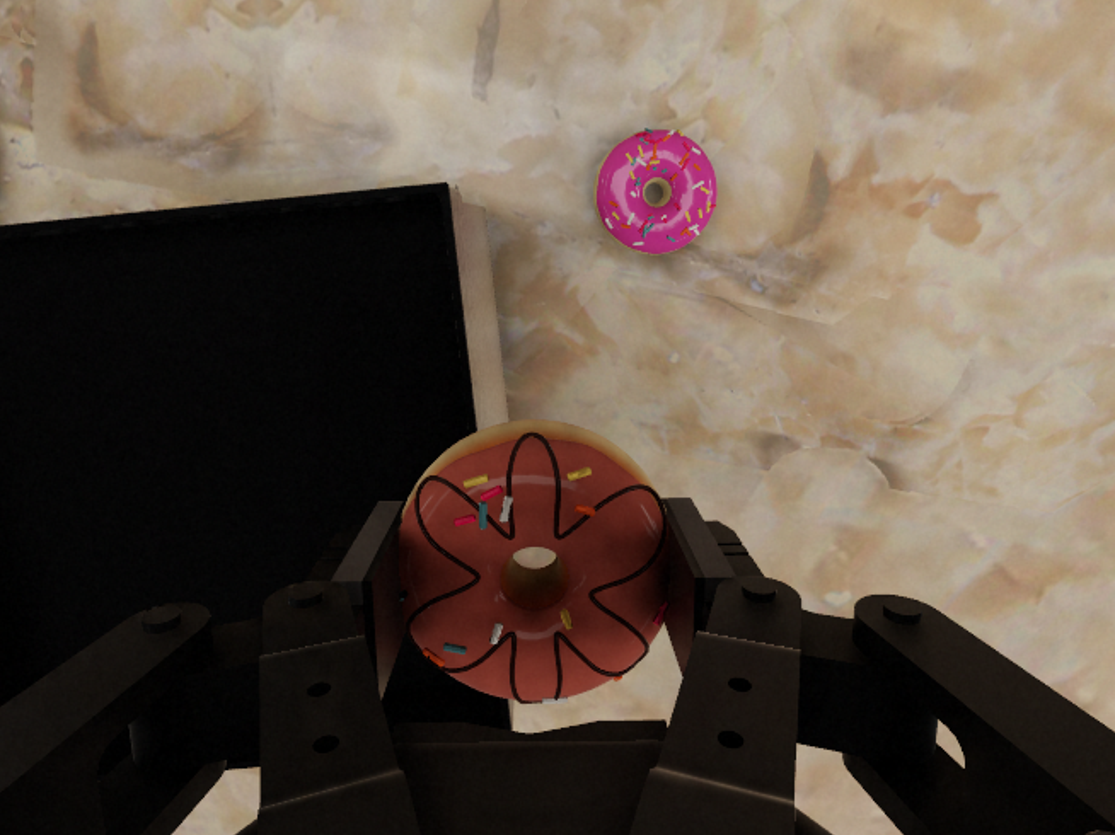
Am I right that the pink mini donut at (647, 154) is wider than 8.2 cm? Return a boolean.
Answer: false
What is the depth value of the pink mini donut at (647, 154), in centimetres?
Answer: 31.7 cm, roughly.
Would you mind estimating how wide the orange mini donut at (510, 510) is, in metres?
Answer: 0.050 m
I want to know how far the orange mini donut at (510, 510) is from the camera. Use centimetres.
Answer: 13.0 cm, roughly.
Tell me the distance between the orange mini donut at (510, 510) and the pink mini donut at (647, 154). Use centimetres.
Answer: About 22.7 cm apart.
